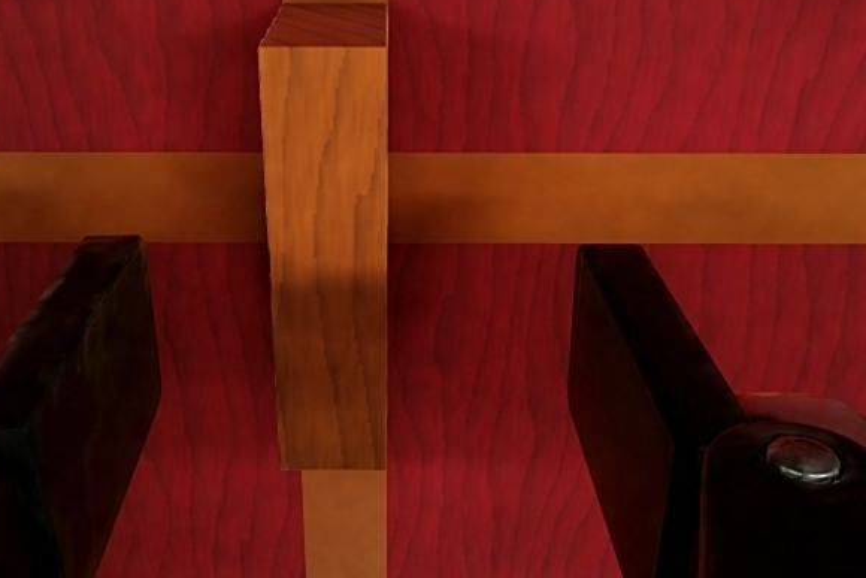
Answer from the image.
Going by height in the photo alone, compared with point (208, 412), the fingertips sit higher.
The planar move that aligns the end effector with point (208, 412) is 1.0 inches left and 1.3 inches down.
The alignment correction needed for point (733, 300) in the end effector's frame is 2.2 inches right and 0.6 inches down.
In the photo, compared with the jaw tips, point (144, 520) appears lower.
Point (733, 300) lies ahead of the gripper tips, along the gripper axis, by 1.1 inches.
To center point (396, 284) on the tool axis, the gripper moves 0.1 inches right and 0.4 inches down.
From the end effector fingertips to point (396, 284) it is 1.2 inches.
